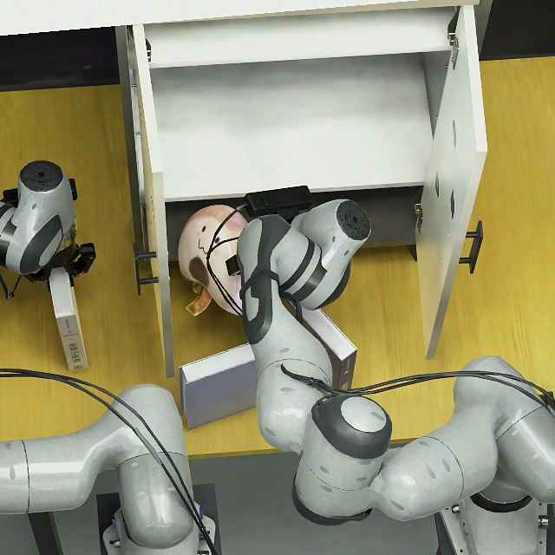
(1) Tell which is farther away: the surface at (158,221) or the surface at (71,299).
Solution: the surface at (71,299)
(2) Depth to the white book seen at (74,338), please.
Solution: 346 cm
(3) how about the surface at (505,496), is it farther than 200 cm from the camera
Write 1 for yes and 0 for no.
Solution: 1
(4) The surface at (255,118) — depth?
Solution: 345 cm
(5) Quick one: depth of the surface at (68,228)?
Solution: 323 cm
(6) Depth-wise, the surface at (157,30) or the surface at (169,101): which comes first?
Solution: the surface at (157,30)
(7) Straight-line distance, the surface at (505,496) to the white book seen at (74,338)?
Solution: 83 cm
